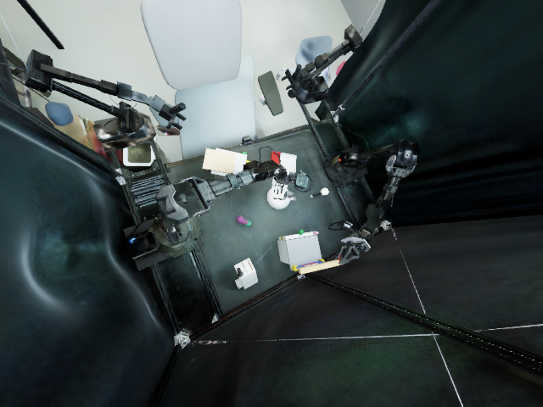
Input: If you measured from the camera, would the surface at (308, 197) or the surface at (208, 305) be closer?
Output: The surface at (208, 305).
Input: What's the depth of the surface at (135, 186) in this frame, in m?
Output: 0.859 metres.
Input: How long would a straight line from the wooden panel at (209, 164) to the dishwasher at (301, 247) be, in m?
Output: 0.527 metres.
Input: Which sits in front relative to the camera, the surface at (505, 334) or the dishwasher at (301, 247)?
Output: The surface at (505, 334).
